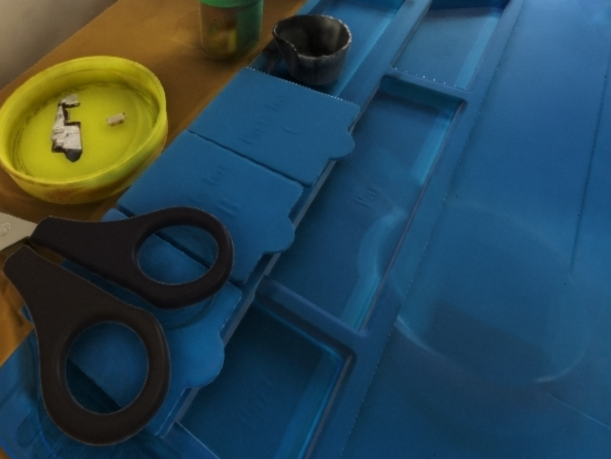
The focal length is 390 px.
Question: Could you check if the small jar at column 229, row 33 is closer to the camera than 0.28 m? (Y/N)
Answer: Y

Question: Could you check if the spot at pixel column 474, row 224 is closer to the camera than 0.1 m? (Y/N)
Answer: N

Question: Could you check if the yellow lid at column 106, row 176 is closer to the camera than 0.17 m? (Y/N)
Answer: Y

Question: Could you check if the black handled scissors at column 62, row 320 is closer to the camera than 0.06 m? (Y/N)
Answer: N

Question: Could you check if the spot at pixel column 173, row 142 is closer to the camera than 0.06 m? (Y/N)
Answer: N

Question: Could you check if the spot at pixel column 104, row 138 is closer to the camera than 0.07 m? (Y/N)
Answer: N

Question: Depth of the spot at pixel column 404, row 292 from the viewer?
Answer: 0.130 m

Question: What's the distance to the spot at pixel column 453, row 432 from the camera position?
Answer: 0.122 m

